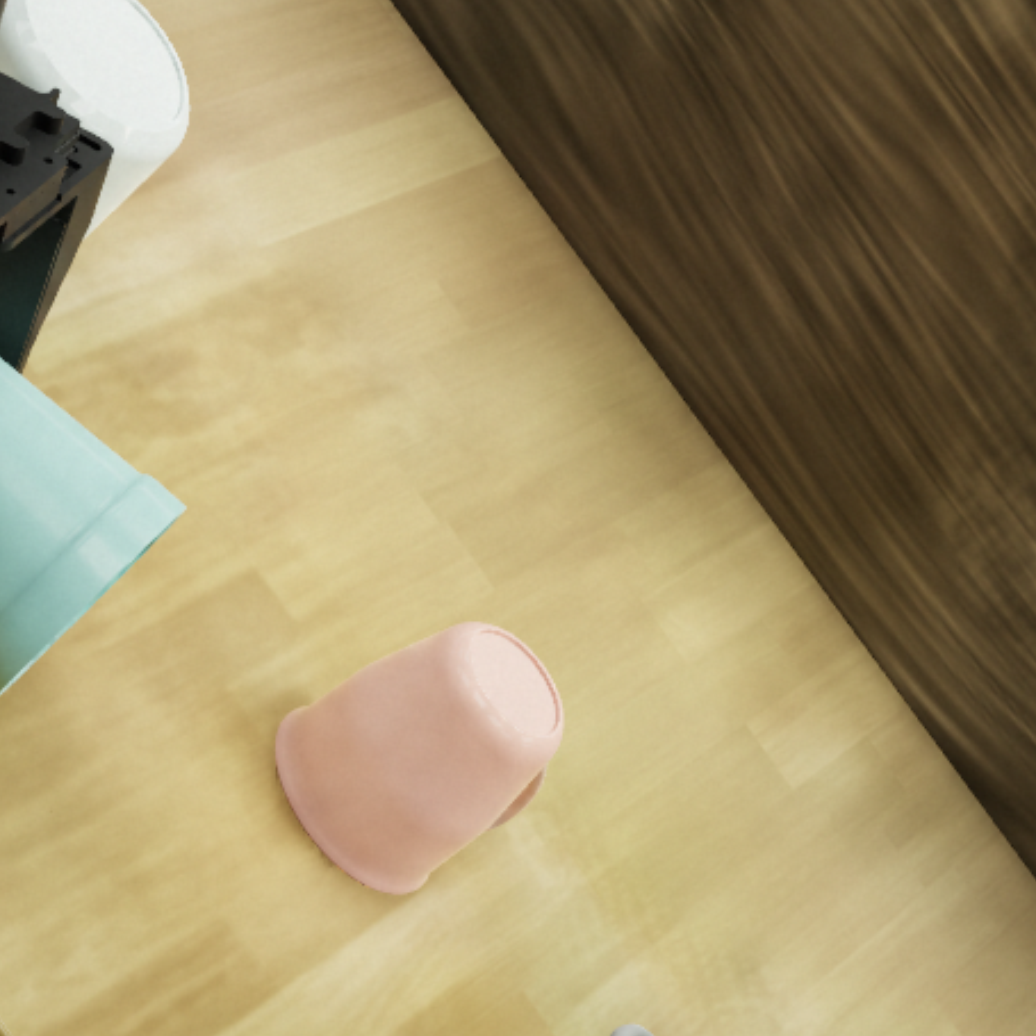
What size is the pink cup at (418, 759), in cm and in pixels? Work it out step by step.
Actual size ≈ 8.2 cm
Edge pixels: (305, 830), (550, 678)
Size in the image = √((550 - 305)² + (830 - 678)²) = 288 px
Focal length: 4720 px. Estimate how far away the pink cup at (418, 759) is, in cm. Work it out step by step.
Depth = focal length · actual size / size in the image = 4720 · 8.2 / 288 = 134.4 cm
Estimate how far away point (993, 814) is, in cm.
163.0
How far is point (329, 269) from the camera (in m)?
1.532
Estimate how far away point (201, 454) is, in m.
1.414
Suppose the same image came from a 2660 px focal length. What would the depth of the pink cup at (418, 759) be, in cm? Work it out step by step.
Depth = focal length · actual size / size in the image = 2660 · 8.2 / 288 = 75.7 cm
